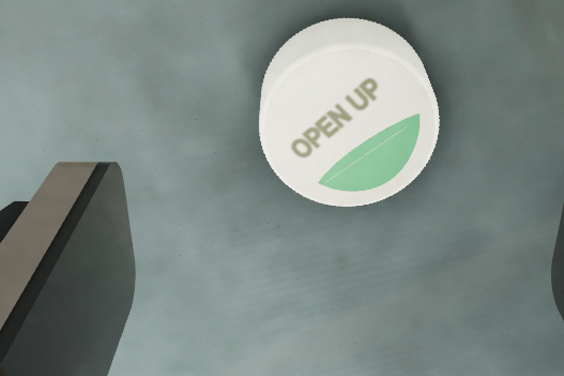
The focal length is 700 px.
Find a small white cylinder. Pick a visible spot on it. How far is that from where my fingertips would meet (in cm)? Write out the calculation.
Where the fingertips would meet: at (345, 233), depth ≈ 9.0 cm
Small white cylinder: at (319, 115), depth ≈ 11.5 cm
Forward = object depth − fingertip depth = 11.5 − 9.0 = 2.5 cm
Right of the fingertips ≈ -0.3 cm
Down from the fingertips ≈ -1.7 cm
Straight-line distance = √(forward² + right² + down²) = √(2.5² + (-0.3)² + (-1.7)²) = 3.0 cm
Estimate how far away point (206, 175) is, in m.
0.136
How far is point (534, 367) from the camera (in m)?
0.160
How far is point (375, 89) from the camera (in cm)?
11.3
